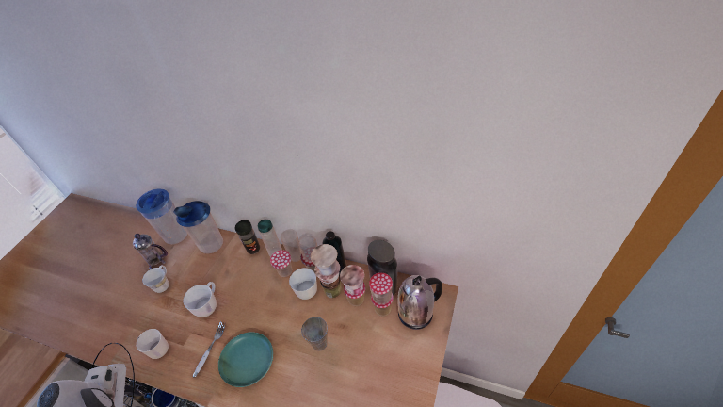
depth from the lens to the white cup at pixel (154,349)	141 cm
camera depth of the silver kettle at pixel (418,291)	133 cm
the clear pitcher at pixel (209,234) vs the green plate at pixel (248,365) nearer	the green plate
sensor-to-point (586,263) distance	124 cm
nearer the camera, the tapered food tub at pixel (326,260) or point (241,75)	point (241,75)
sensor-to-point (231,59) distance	111 cm
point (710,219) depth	105 cm
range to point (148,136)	150 cm
